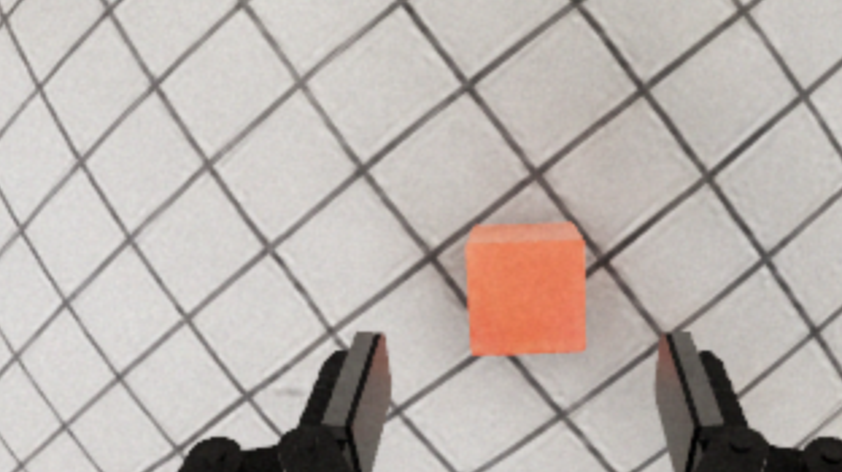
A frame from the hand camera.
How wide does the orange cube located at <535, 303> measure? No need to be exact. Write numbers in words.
four centimetres

